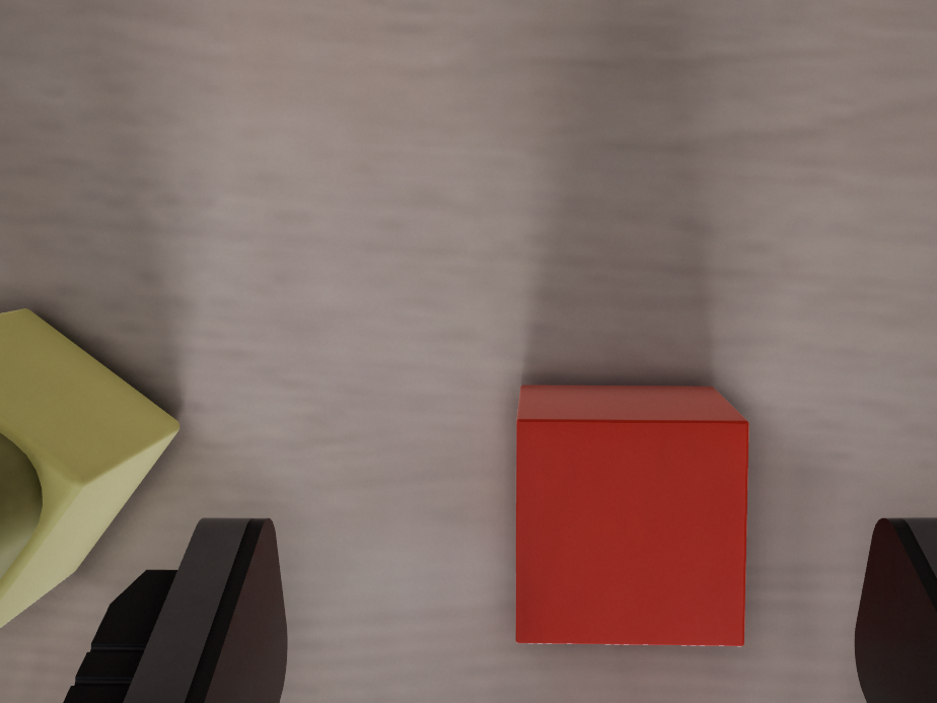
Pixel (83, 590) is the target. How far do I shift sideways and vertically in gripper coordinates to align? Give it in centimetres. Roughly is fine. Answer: 8 centimetres to the left, 4 centimetres down
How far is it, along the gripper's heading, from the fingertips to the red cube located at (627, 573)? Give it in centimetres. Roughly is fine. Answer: about 2 centimetres
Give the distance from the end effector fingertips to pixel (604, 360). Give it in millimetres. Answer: about 60 millimetres
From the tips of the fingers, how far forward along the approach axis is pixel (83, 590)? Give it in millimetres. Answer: about 47 millimetres
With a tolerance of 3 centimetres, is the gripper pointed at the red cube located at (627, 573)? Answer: yes
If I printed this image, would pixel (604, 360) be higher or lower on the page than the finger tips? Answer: higher
